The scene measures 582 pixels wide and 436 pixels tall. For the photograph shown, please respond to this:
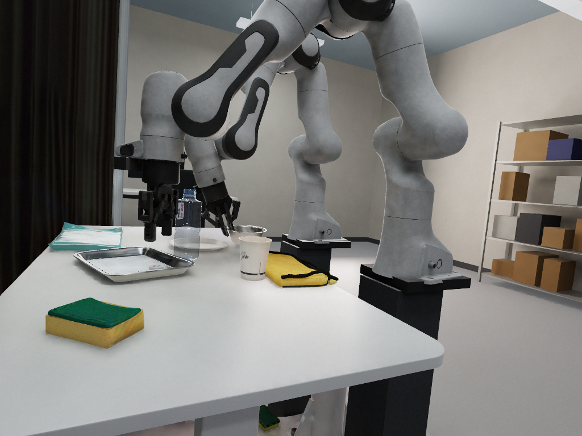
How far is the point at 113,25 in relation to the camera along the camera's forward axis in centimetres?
136.7

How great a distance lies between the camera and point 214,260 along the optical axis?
92.9 centimetres

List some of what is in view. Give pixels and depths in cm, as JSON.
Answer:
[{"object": "steel tray", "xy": [136, 265], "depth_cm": 81.6}, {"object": "yellow towel", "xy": [279, 263], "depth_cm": 89.9}, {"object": "white plate", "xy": [211, 243], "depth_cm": 115.4}, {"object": "white paper cup", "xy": [252, 263], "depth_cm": 76.1}, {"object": "plastic bottle", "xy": [185, 247], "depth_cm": 87.6}]

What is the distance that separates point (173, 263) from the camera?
83.1cm

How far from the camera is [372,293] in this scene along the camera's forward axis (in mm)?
866

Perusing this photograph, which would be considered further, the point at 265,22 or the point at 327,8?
the point at 327,8

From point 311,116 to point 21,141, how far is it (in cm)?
94.6

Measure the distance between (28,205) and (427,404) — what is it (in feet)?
4.397

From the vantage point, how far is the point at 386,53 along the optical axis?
0.766 meters

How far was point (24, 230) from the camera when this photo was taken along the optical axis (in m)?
1.181

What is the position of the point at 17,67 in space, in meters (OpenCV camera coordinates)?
(-0.861, -0.474, 1.123)

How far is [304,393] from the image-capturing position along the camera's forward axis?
0.390m

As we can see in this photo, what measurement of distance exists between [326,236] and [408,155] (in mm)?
529

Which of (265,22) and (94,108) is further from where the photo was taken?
(94,108)

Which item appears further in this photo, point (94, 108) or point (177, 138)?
point (94, 108)

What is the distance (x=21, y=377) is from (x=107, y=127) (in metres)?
1.225

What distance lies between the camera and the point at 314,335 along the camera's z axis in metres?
0.514

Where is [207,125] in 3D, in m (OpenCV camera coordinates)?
(-0.150, -0.166, 0.638)
